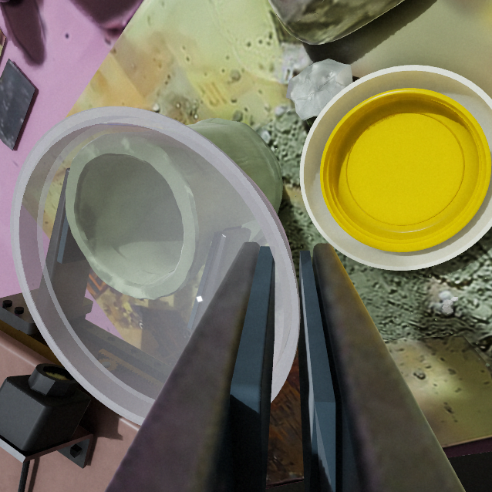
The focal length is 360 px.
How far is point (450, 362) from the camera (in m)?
0.193
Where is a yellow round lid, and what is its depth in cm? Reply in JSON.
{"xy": [407, 140], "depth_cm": 15.6}
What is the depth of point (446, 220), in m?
0.159
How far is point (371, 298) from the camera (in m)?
0.194
